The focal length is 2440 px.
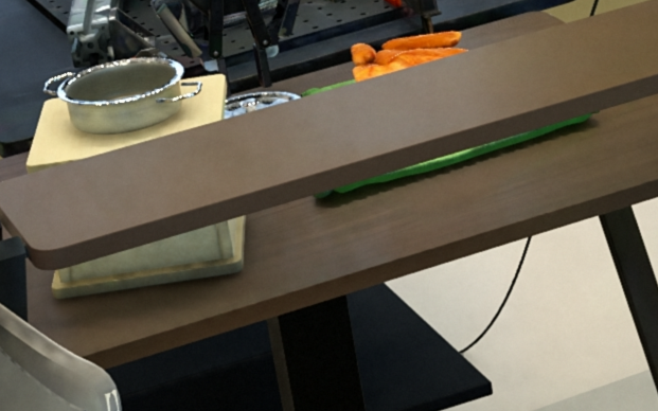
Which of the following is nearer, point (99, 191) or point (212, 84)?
point (99, 191)

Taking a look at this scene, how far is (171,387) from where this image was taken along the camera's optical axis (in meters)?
2.733

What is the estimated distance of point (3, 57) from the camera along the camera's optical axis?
7.996 feet

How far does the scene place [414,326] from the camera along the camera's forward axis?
3010mm

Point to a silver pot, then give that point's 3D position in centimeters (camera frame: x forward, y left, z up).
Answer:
[148, 79], at (194.0, 14.3, 10.0)

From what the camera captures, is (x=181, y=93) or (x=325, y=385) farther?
(x=325, y=385)

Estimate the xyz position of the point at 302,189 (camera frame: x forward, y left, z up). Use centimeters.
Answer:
(169.1, 1.8, 1.1)

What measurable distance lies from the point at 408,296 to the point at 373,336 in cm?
48.8

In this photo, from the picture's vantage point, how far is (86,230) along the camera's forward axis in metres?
1.659

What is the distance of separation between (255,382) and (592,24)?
989mm

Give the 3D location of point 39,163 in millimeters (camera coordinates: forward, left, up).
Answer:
(1836, 217, 31)

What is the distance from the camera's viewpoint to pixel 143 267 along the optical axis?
1877 mm

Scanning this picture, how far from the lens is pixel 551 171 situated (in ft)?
6.432

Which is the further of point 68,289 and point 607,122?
point 607,122

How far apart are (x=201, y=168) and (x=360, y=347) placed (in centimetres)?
127.1

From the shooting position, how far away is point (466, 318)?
133.36 inches

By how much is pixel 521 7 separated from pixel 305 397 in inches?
18.09

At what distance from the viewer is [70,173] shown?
1761mm
